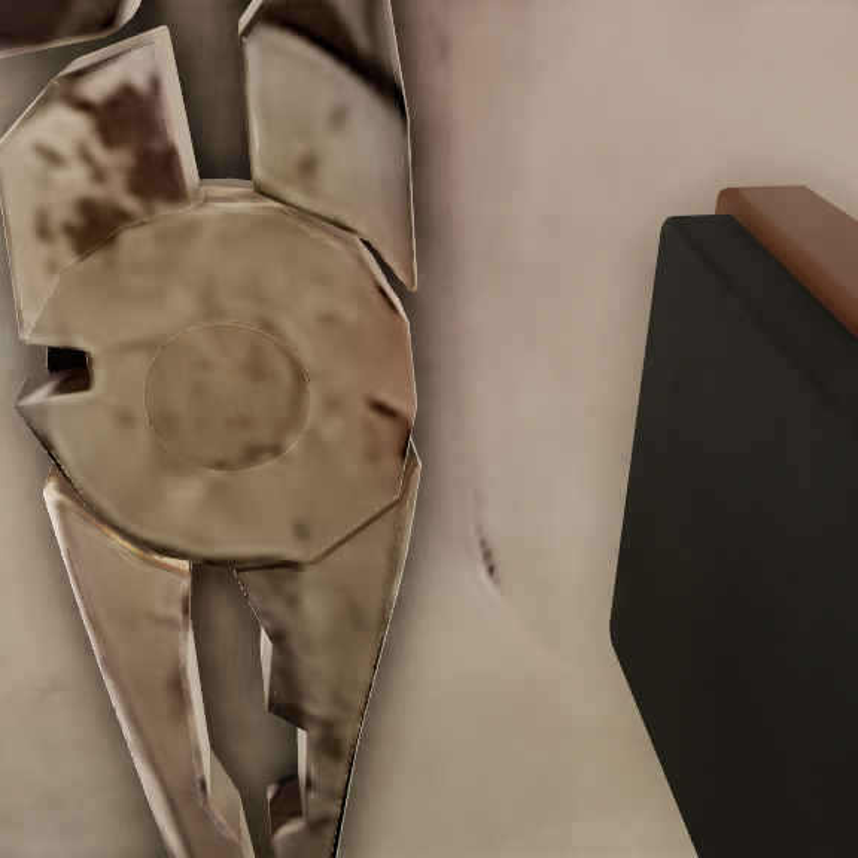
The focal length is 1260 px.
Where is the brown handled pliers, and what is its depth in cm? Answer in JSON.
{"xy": [221, 440], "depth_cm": 8.4}
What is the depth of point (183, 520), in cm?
8.7
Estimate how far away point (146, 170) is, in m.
0.078
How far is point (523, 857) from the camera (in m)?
0.112
